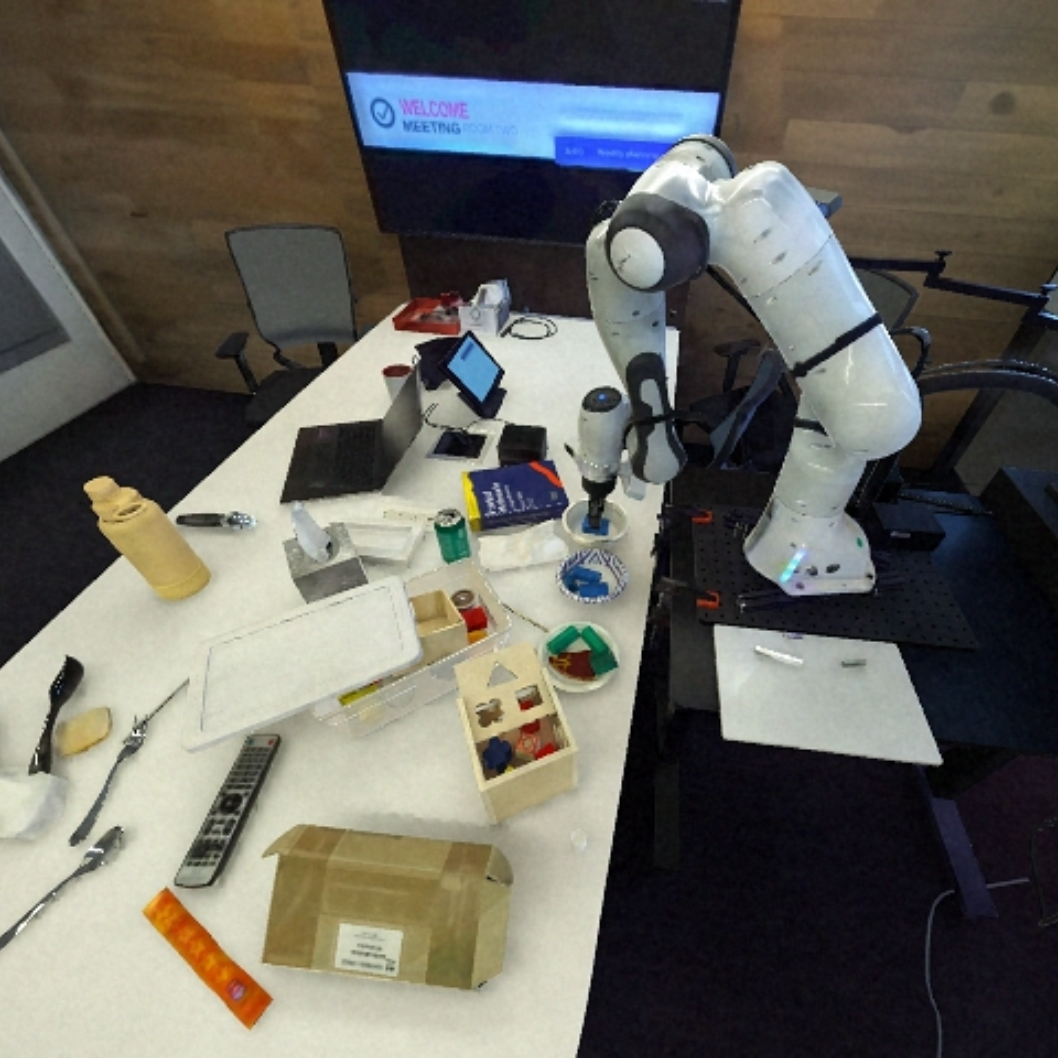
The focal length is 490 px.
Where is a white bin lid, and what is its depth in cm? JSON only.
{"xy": [232, 664], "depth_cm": 77.9}
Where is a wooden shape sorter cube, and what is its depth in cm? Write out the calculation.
Location: (563, 761)
Edges: (489, 652), (539, 804)
Size in the image = sqrt((539 - 489)**2 + (804 - 652)**2) = 160 px
True size ~ 23.7 cm
Depth = focal length * true size / size in the image = 490 * 23.7 / 160 = 72.6 cm
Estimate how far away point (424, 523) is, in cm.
115.2
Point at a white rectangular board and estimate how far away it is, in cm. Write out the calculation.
Location: (867, 691)
Edges: (718, 683), (918, 704)
Size in the image = sqrt((918 - 718)**2 + (704 - 683)**2) = 201 px
True size ~ 29.6 cm
Depth = focal length * true size / size in the image = 490 * 29.6 / 201 = 72.2 cm
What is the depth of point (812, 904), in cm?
129.3
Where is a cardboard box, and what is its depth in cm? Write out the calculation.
Location: (391, 915)
Edges: (271, 894), (506, 921)
Size in the image = sqrt((506 - 271)**2 + (921 - 894)**2) = 237 px
True size ~ 28.1 cm
Depth = focal length * true size / size in the image = 490 * 28.1 / 237 = 58.1 cm
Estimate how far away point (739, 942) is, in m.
1.232
